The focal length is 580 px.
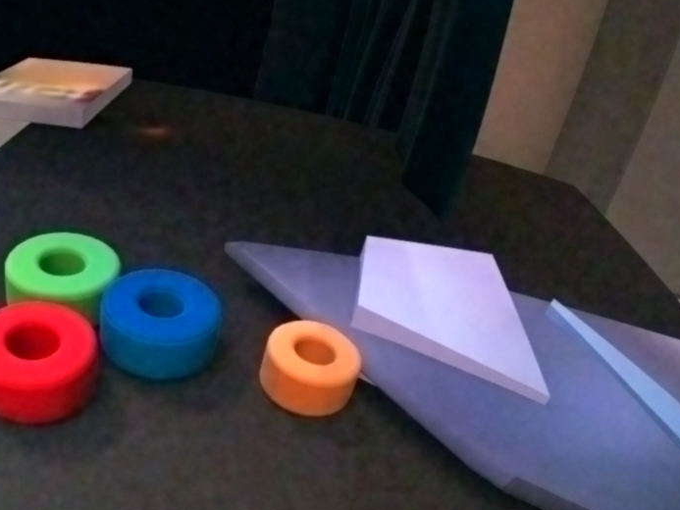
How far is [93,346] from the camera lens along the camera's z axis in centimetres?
13.9

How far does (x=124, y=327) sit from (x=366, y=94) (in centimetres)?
58.9

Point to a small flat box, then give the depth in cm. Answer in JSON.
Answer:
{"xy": [54, 79], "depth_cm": 33.3}

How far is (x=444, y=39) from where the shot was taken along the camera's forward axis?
31.6 centimetres

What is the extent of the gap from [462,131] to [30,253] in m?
0.22

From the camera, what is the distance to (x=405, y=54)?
1.610ft

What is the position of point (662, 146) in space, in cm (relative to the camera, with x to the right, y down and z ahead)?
(94.7, -32.9, 151.9)

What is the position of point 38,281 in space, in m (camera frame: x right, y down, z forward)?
(-0.088, 0.007, 0.154)

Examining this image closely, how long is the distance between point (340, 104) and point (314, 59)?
0.44 metres

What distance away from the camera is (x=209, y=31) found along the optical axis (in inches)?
41.47

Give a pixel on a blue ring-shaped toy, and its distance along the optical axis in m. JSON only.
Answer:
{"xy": [181, 335], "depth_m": 0.152}

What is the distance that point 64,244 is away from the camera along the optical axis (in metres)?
0.17

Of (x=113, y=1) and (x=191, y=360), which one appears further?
(x=113, y=1)

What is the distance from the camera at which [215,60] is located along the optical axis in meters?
1.09

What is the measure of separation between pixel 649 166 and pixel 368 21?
3.837ft

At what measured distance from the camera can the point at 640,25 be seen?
153.9cm

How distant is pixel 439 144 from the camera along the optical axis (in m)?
0.32

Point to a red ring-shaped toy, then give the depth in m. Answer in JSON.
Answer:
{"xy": [19, 384], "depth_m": 0.121}
